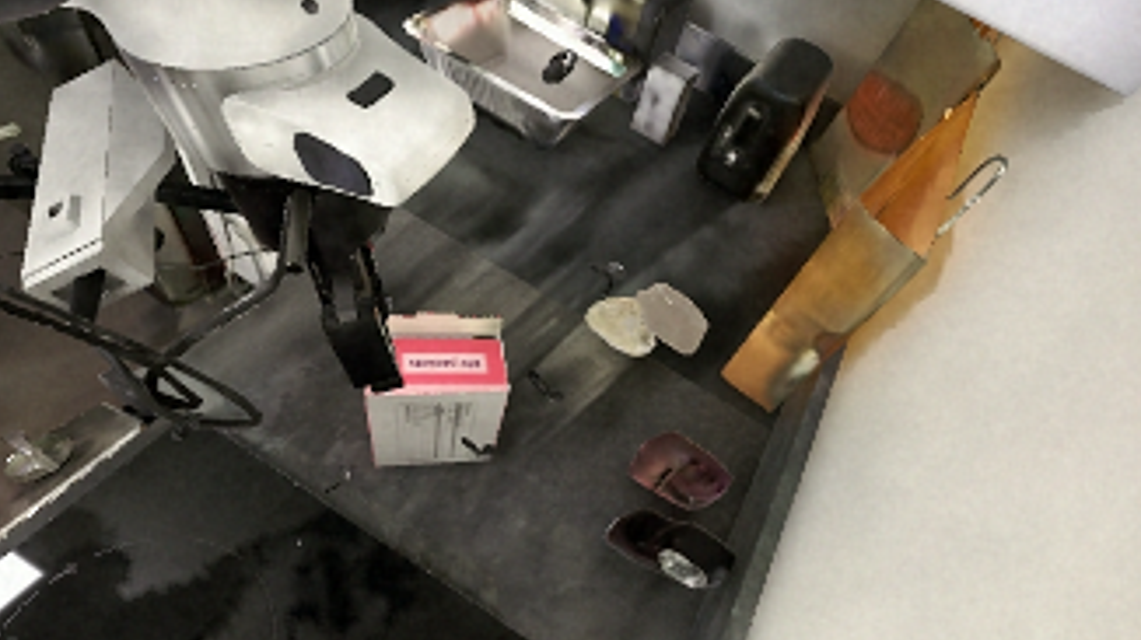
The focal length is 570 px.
Prompt: Is the black toaster at (796, 89)'s width under 180 mm?
Response: yes

Prompt: How far does the black toaster at (796, 89) extend at its longest?
Response: approx. 310 mm

Prompt: Which is nearer in depth, the black toaster at (796, 89) or the dark rounded block?
Response: the dark rounded block

